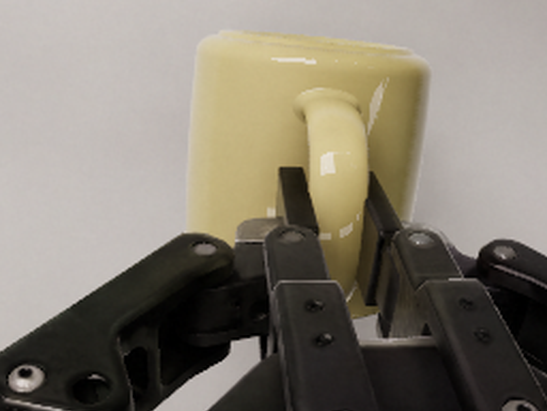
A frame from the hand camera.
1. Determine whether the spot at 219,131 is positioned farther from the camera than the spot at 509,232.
no
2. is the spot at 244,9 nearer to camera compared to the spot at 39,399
no
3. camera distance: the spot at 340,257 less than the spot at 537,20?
yes
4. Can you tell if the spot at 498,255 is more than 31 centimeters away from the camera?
no
